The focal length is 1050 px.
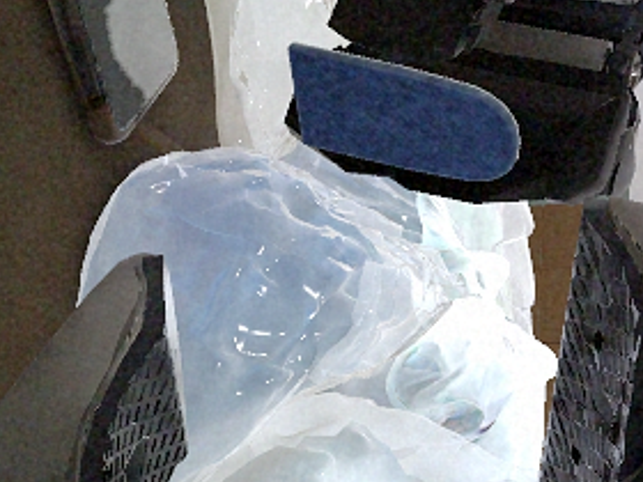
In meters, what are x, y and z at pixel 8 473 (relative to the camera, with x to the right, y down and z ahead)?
(-0.029, 0.021, 0.101)

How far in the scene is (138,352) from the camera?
111mm

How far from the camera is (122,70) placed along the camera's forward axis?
431mm

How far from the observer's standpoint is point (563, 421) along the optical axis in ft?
0.375

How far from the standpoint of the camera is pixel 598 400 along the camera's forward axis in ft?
0.337

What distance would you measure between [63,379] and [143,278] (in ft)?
0.050

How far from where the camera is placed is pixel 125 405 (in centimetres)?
10.8

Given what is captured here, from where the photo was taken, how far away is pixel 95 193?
1.411ft

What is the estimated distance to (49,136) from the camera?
39.8 centimetres

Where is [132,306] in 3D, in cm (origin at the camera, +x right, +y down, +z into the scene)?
(-2.0, 0.7, 11.5)

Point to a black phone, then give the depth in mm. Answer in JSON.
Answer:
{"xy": [120, 60], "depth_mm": 430}

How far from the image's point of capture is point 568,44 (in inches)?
7.69
